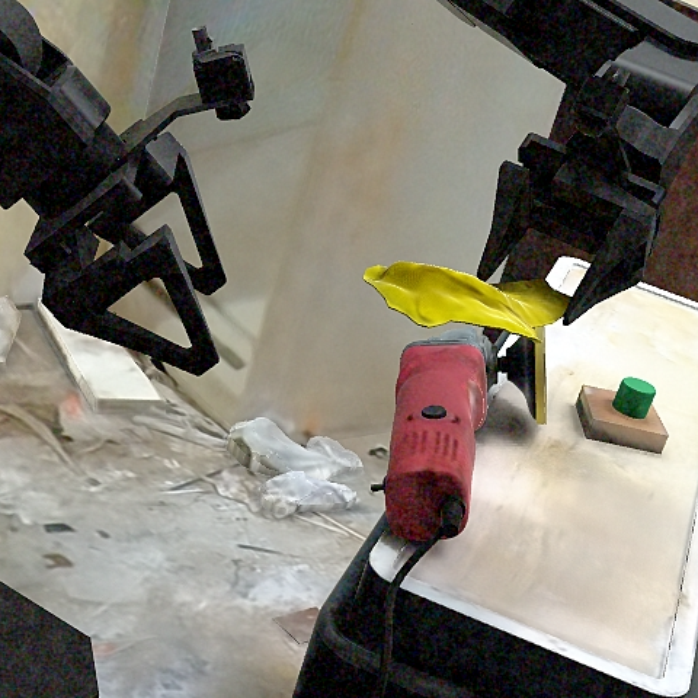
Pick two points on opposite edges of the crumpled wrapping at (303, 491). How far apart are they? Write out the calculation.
Real size ~ 14.7 cm
Endpoints: (259, 495), (348, 487)
Size in the image = sqrt((348 - 259)**2 + (495 - 487)**2) = 89 px
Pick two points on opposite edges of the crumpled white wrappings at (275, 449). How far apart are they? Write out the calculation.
Real size ~ 21.6 cm
Endpoints: (228, 435), (349, 472)
Size in the image = sqrt((349 - 228)**2 + (472 - 435)**2) = 127 px
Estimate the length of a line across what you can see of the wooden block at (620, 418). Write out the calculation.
Real size ~ 7.3 cm
Endpoints: (577, 409), (665, 428)
Size in the image = sqrt((665 - 577)**2 + (428 - 409)**2) = 90 px
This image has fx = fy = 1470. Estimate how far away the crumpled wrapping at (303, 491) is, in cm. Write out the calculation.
Depth = focal length * real size / size in the image = 1470 * 14.7 / 89 = 242.8 cm
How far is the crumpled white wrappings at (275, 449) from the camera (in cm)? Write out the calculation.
Depth = focal length * real size / size in the image = 1470 * 21.6 / 127 = 250.0 cm
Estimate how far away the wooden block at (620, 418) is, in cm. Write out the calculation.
Depth = focal length * real size / size in the image = 1470 * 7.3 / 90 = 119.2 cm
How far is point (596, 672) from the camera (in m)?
0.885
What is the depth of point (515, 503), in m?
1.052
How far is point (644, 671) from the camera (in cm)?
90.2
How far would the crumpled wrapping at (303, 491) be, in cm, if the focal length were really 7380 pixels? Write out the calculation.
Depth = focal length * real size / size in the image = 7380 * 14.7 / 89 = 1218.9 cm
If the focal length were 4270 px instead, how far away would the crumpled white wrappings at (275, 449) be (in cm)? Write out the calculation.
Depth = focal length * real size / size in the image = 4270 * 21.6 / 127 = 726.2 cm
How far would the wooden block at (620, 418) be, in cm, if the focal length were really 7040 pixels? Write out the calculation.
Depth = focal length * real size / size in the image = 7040 * 7.3 / 90 = 571.0 cm
